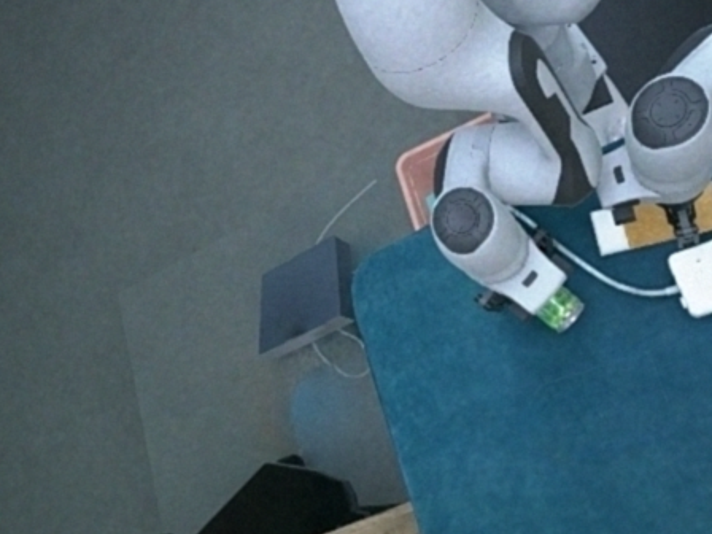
(1) Under 20 inches from the camera, the spot at (x=599, y=404)? (yes/no)
Solution: no
(2) How far back from the lens is the spot at (x=571, y=226)? Answer in inches. Number only.
Solution: 41.3
(3) From where this photo was taken, how far away is the spot at (x=280, y=328)? Answer in inches. Number only.
Solution: 76.7
(4) Which is the far one, the spot at (x=657, y=108) or the spot at (x=448, y=526)?
Solution: spot at (x=448, y=526)
(5) Find the depth of the spot at (x=512, y=352). Answer in inches. Number only.
Solution: 41.2
(6) Where along the depth axis is the spot at (x=267, y=325), counting from the camera? Answer in inches. Number only.
Solution: 77.5
(7) Estimate how far the spot at (x=599, y=404) lies from the spot at (x=657, y=108) in the physical scene. Answer in inches. Number only.
Solution: 18.5
